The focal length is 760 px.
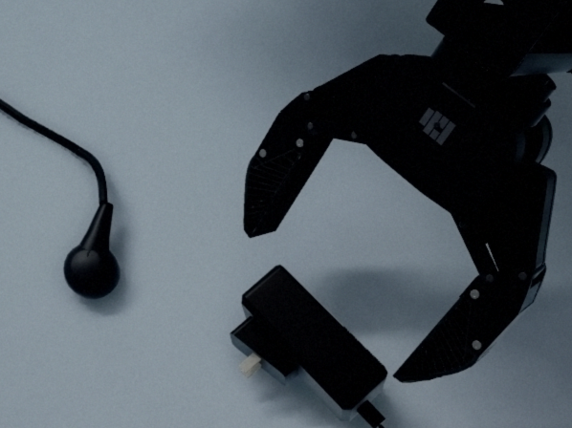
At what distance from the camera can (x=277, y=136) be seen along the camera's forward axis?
1.336 feet

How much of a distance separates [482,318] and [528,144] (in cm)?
8.3

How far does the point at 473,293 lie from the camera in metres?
0.36

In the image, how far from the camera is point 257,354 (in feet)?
1.40

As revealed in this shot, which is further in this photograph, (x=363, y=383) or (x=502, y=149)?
(x=363, y=383)

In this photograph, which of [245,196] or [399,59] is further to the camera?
[245,196]

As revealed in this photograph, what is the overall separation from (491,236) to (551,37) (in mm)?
93

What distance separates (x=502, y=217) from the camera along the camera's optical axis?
35.4cm

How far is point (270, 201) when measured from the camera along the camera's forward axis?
1.365ft

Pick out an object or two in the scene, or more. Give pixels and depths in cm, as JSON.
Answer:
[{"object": "black power adapter", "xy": [311, 335], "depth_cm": 41.7}]

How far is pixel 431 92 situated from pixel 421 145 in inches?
0.94

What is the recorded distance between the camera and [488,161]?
0.33 metres

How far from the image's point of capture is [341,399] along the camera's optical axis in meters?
0.40

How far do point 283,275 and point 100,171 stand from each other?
0.501ft

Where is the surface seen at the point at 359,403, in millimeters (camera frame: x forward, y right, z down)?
(408, 39, 101)

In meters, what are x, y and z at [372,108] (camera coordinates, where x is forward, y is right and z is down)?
(0.360, 0.040, -0.049)

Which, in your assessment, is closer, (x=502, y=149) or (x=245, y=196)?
(x=502, y=149)

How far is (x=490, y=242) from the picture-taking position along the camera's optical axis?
359 mm
